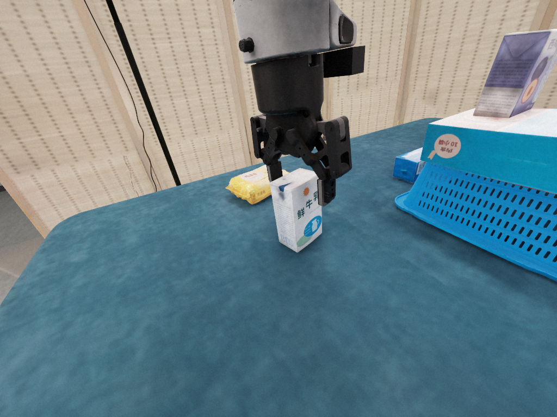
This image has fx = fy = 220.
From this vantage point, how far off is the large food box located at (x=509, y=152)?
Maybe 24.0cm.
distance camera the blue basket located at (x=540, y=264)
Maybe 26.6cm.
Distance from camera to the lamp stand located at (x=117, y=21): does it exceed 30cm?
yes
farther from camera: the point at (x=107, y=195) or the point at (x=290, y=184)?
The point at (x=107, y=195) is further.
Give me the range from the camera to the yellow snack packet located at (x=251, y=183).
Looks like 47.2cm.
Between the blue basket located at (x=540, y=264) and the point at (x=283, y=121), how far is it?
I get 35.6cm.
What is the distance between the camera and the point at (x=341, y=23)?
That's 21.7cm.
Camera distance of the point at (x=101, y=71)?
Around 81.3cm.
